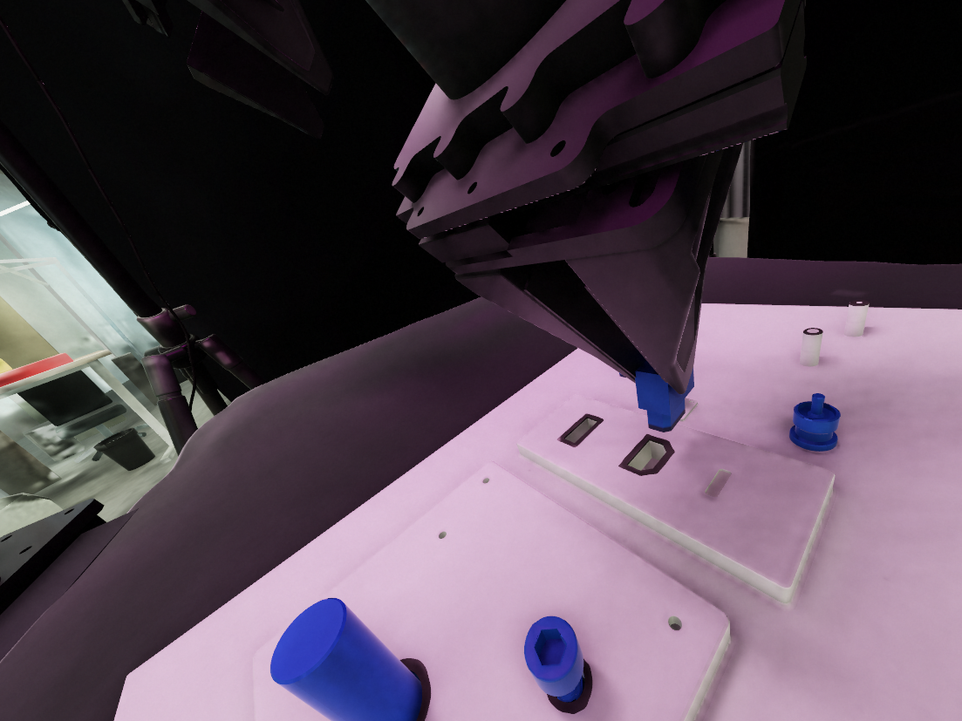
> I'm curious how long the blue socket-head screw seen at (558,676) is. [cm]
2.1
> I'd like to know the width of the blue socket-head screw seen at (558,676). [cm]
1.3
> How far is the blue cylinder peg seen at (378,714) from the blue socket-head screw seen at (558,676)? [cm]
4.5
